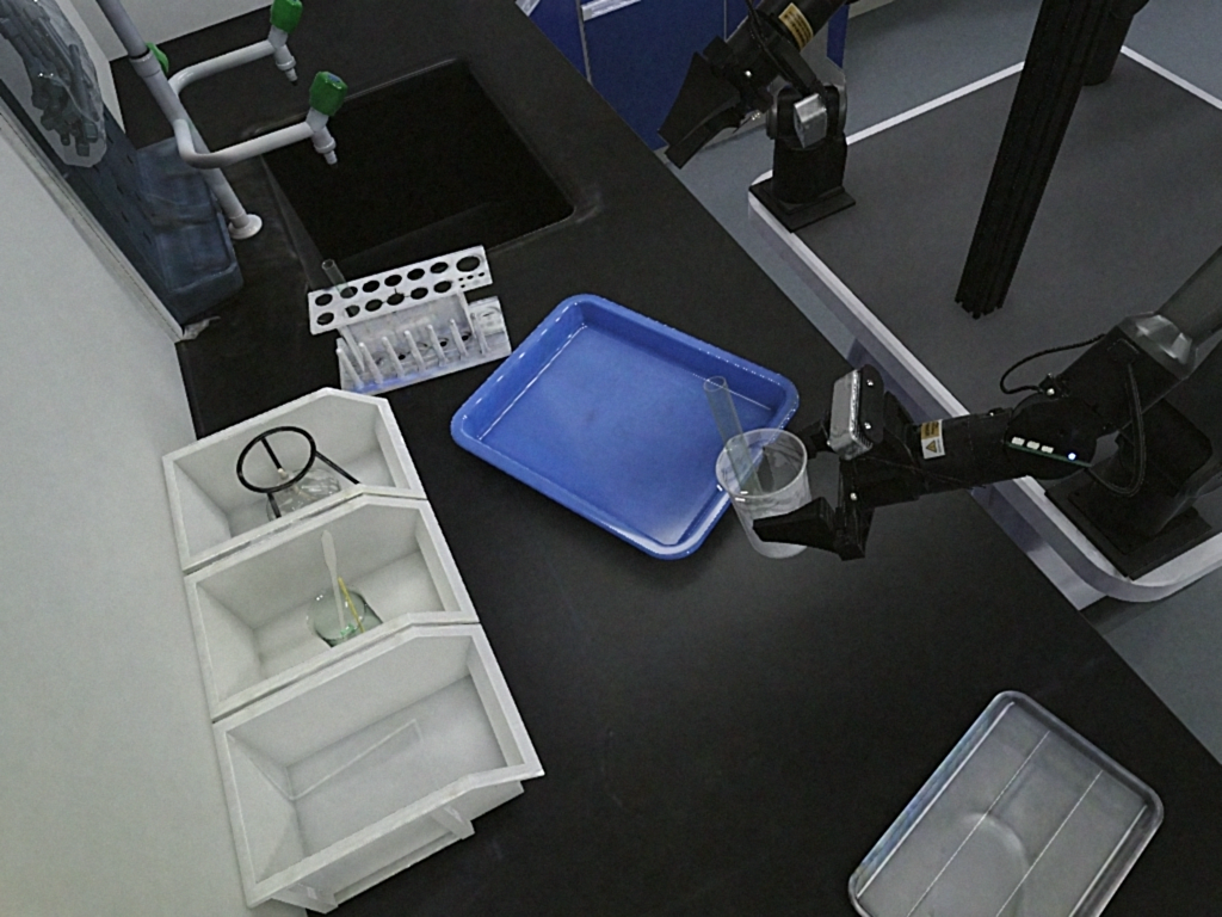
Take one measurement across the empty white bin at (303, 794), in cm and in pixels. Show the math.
Actual size ≈ 19.3 cm
Opposite edges: (318, 672), (412, 864)
Apparent size = sqrt((412 - 318)^2 + (864 - 672)^2) = 214 px
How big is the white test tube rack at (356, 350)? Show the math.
Actual size ≈ 22.4 cm
Opposite edges: (337, 345), (498, 300)
Apparent size = sqrt((498 - 337)^2 + (345 - 300)^2) = 167 px
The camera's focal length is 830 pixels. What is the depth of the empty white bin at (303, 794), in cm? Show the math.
Distance from the camera = focal length * actual size / apparent size = 830 * 19.3 / 214 = 74.9 cm
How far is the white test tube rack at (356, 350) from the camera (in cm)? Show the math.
Distance from the camera = focal length * actual size / apparent size = 830 * 22.4 / 167 = 111.3 cm
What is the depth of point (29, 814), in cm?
44.8
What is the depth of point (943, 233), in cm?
110.2
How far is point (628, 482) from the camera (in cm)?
94.5
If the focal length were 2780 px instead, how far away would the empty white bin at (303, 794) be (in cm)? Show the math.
Distance from the camera = focal length * actual size / apparent size = 2780 * 19.3 / 214 = 250.7 cm
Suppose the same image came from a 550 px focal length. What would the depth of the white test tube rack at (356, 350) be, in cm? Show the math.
Distance from the camera = focal length * actual size / apparent size = 550 * 22.4 / 167 = 73.8 cm
